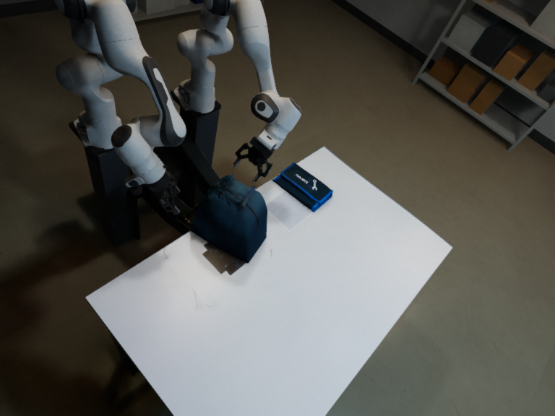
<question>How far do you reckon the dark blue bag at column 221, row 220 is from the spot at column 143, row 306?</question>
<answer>The vector from the dark blue bag at column 221, row 220 to the spot at column 143, row 306 has a length of 1.2 ft.</answer>
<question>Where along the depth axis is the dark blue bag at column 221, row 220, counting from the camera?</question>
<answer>Looking through the camera, the dark blue bag at column 221, row 220 is about 4.2 ft away.</answer>
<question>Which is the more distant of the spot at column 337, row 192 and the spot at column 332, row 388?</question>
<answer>Seen from the camera, of the spot at column 337, row 192 and the spot at column 332, row 388 the further one is the spot at column 337, row 192.</answer>
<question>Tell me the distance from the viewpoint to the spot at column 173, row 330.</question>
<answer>In camera coordinates, the spot at column 173, row 330 has a depth of 4.0 ft.</answer>
